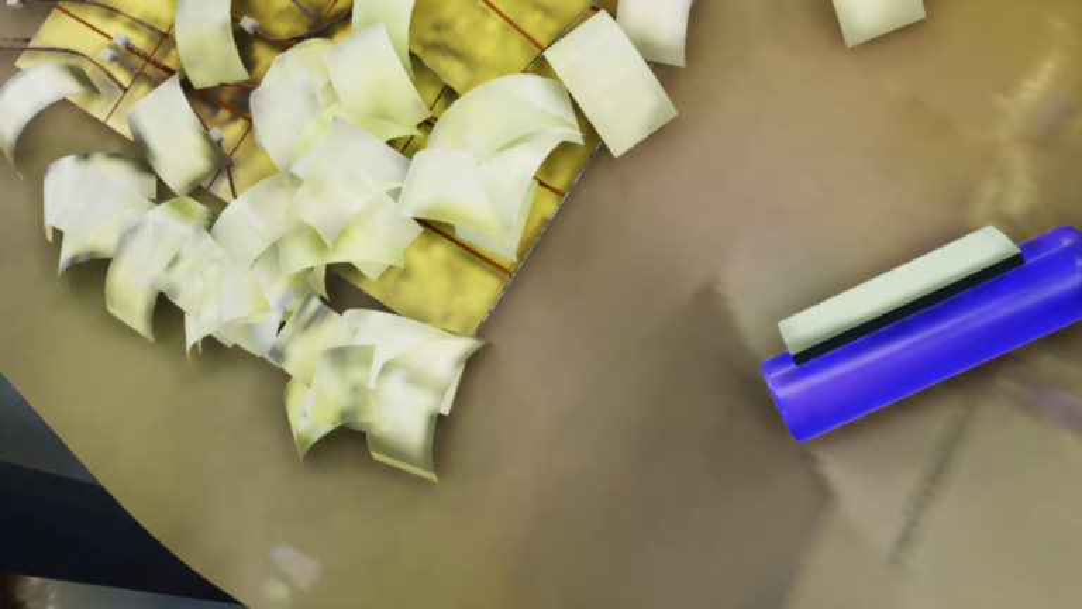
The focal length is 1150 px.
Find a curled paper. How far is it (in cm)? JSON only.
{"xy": [171, 141], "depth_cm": 31.8}
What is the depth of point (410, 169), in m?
0.289
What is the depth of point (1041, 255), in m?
0.224
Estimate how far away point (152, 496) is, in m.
0.300
